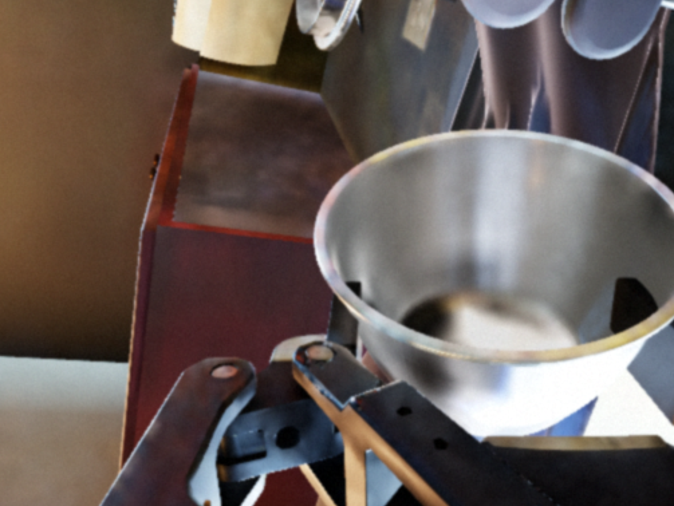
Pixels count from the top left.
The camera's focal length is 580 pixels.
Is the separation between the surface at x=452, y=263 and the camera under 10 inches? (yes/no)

yes

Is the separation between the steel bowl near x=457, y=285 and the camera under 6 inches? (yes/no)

no

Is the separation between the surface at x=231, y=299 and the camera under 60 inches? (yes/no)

yes

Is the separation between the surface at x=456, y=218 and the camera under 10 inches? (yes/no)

yes

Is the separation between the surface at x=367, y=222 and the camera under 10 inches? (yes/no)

yes

